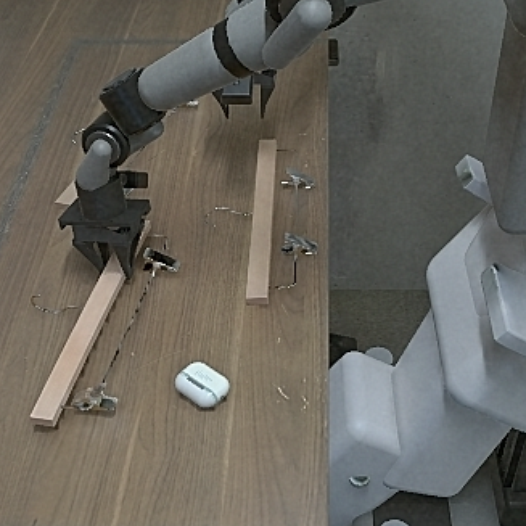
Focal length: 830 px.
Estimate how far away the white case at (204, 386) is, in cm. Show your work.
True size ≈ 5.8 cm
Edge pixels: (181, 371), (221, 397)
Size in pixels = √((221 - 181)² + (397 - 371)²) = 48 px
Depth = focal length · true size / size in pixels = 830 · 5.8 / 48 = 100.3 cm
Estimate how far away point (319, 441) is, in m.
0.924
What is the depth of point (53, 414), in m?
0.919
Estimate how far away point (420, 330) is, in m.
1.469
